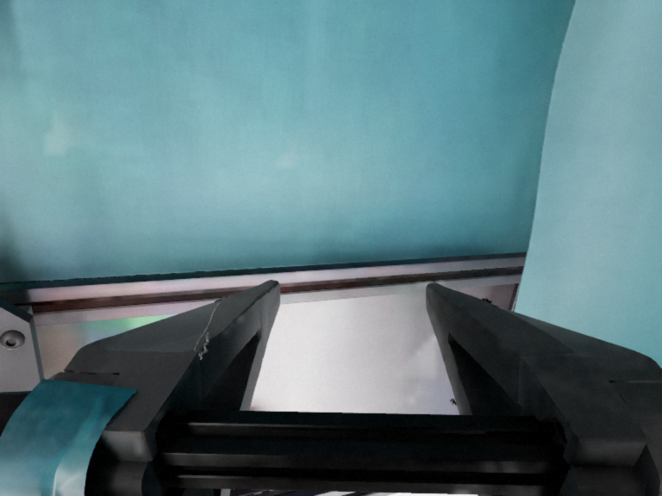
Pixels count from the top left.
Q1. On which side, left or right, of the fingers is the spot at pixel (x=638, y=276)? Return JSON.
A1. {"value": "right"}

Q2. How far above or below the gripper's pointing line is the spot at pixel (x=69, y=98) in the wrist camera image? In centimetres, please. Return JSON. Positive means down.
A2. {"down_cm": -5.7}

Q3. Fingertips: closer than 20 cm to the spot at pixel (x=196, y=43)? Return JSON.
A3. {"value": true}

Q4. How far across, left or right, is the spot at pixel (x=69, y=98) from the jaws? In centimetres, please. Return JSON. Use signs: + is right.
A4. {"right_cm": -12.0}

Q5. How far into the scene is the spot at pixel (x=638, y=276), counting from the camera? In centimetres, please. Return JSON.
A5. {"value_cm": 25.7}

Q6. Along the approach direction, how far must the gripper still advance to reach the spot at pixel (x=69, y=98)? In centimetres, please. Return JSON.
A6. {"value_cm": 5.7}

